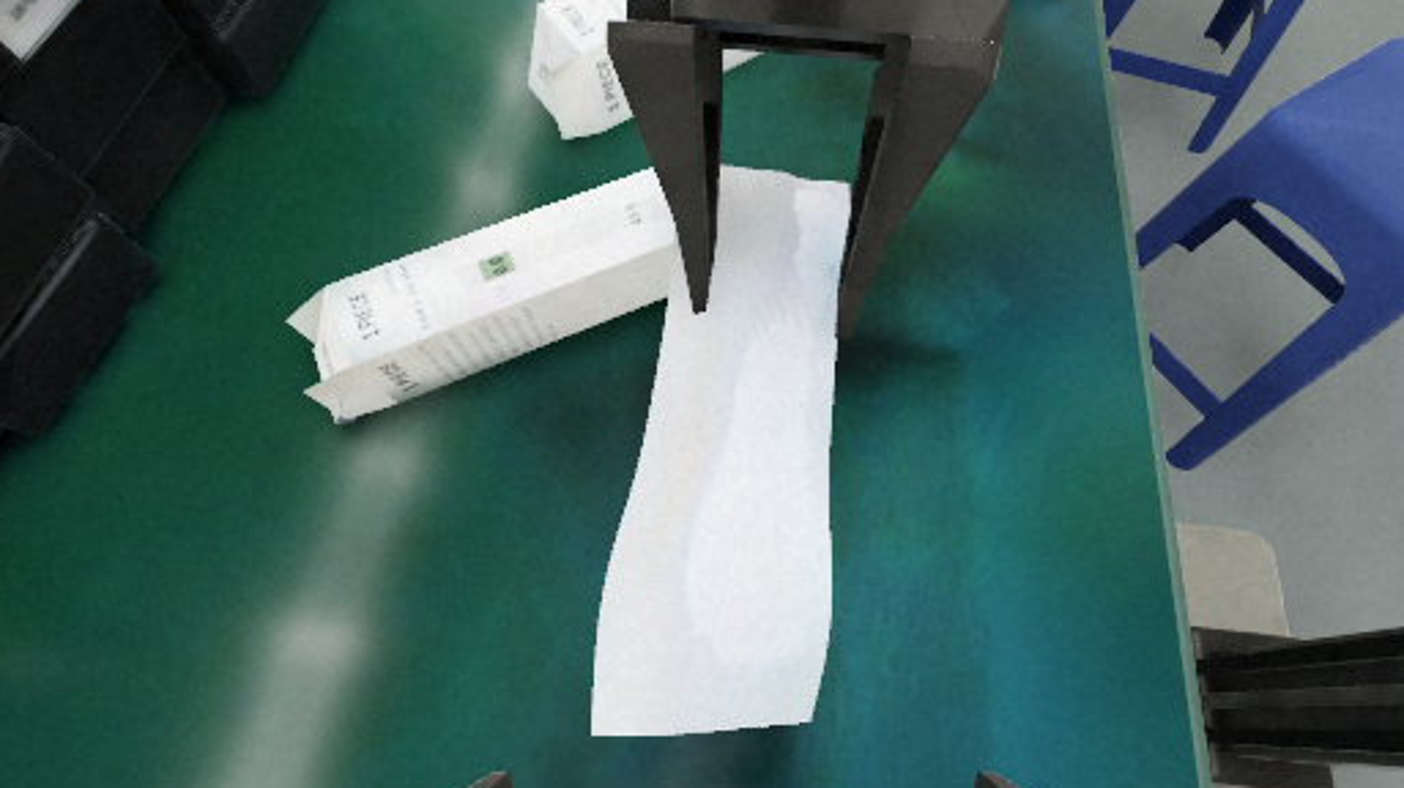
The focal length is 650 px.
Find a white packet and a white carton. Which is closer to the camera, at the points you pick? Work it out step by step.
White packet: pixel (732, 636), depth ≈ 15.0 cm
White carton: pixel (565, 272), depth ≈ 27.0 cm
Comparison: 15.0 < 27.0
Closer to the camera: white packet
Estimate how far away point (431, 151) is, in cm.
34.6
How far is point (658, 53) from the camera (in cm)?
14.2
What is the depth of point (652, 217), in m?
0.28
